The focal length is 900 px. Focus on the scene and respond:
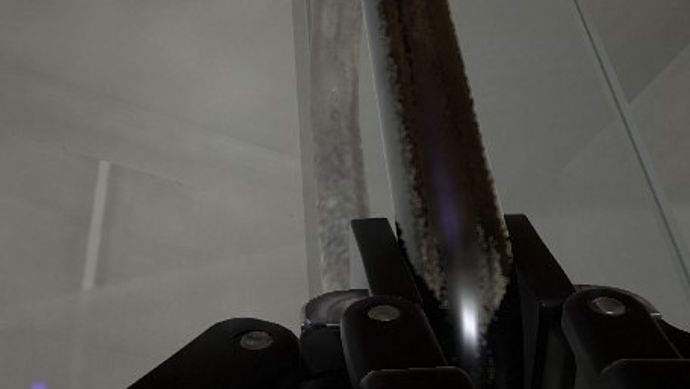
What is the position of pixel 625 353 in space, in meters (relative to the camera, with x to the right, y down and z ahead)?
(0.035, 0.020, 0.115)

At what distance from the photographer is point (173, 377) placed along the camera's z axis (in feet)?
0.36

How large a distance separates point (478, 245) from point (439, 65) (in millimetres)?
43

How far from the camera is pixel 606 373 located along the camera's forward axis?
10.8 cm

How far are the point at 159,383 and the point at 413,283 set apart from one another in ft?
0.16

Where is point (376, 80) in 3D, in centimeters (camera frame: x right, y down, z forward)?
(0.6, -2.3, 17.9)

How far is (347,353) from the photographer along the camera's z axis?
0.385ft

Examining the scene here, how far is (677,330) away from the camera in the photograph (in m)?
0.13

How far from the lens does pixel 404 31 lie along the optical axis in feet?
0.59

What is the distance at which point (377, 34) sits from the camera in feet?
0.60

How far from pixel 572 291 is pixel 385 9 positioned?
7.6cm

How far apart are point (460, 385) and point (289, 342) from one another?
0.03 m

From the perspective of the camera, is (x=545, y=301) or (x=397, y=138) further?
(x=397, y=138)

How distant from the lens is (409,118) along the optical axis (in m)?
0.16

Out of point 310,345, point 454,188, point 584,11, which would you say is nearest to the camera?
point 310,345

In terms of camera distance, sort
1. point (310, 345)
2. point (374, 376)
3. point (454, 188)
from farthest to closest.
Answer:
point (454, 188)
point (310, 345)
point (374, 376)

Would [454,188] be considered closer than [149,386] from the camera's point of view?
No

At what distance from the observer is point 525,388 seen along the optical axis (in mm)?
144

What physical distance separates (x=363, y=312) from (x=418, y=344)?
0.037 feet

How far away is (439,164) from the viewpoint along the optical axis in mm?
154

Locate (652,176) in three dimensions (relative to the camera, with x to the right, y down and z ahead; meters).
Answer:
(0.084, -0.005, 0.251)

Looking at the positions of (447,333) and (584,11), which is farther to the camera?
(584,11)
